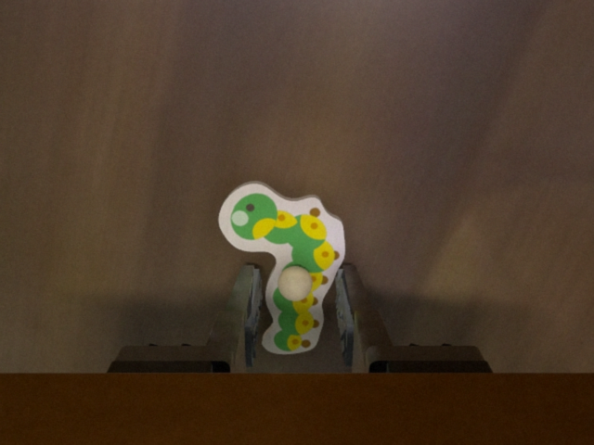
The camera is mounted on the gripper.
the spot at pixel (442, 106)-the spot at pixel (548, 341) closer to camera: spot at pixel (442, 106)
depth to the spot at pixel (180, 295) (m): 0.212
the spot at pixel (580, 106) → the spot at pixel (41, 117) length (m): 0.184
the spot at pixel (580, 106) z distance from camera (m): 0.185
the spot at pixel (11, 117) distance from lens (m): 0.187
